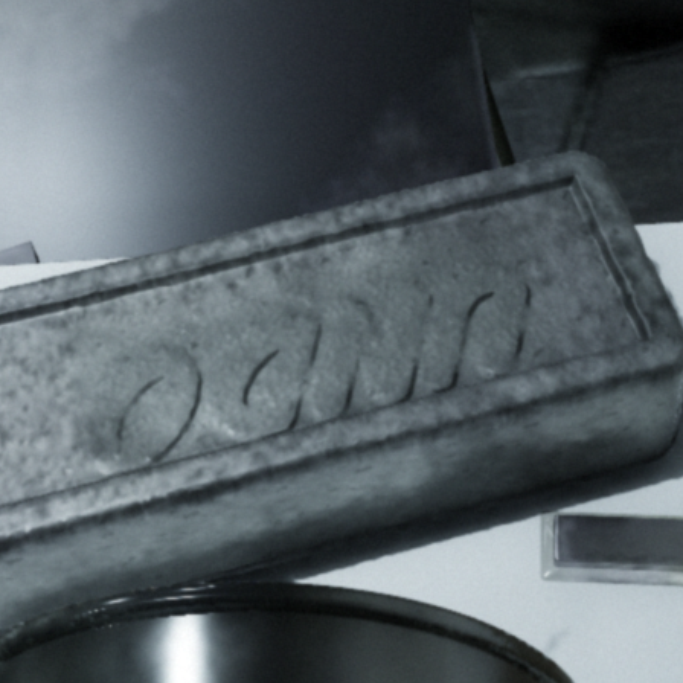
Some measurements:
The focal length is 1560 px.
Query: What's farther from the viewpoint: point (38, 609) or point (308, 680)?
Result: point (38, 609)
Query: What's farther from the viewpoint: point (409, 642) or the dark grey eraser at (87, 448)?
Result: the dark grey eraser at (87, 448)
Query: What's farther from the viewpoint: point (217, 299) or point (189, 656)?
Result: point (217, 299)
